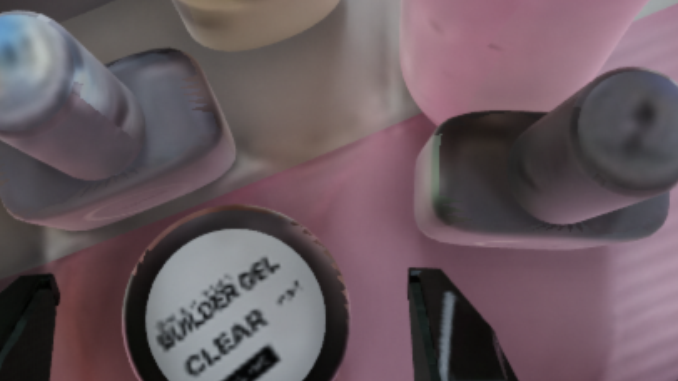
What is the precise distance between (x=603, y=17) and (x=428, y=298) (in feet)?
0.139

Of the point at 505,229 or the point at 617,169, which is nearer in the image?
the point at 617,169

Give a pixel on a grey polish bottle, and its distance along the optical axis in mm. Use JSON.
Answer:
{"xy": [468, 172], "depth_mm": 142}

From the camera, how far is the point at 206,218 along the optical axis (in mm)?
144

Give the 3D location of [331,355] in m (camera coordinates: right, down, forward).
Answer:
(-0.001, 0.026, 0.143)

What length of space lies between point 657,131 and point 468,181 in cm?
4.0

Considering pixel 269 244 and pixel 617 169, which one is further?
pixel 269 244

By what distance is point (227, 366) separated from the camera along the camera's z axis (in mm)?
142

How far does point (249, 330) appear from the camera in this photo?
14.2 centimetres

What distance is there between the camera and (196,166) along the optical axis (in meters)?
0.150

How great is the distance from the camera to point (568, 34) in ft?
0.386

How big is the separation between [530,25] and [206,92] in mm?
55

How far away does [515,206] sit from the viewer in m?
0.140

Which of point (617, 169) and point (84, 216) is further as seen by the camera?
point (84, 216)

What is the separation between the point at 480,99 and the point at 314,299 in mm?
43

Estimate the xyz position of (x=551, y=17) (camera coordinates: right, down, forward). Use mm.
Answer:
(26, -21, 112)

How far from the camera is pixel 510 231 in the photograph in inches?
5.59

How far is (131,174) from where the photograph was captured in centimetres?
14.1
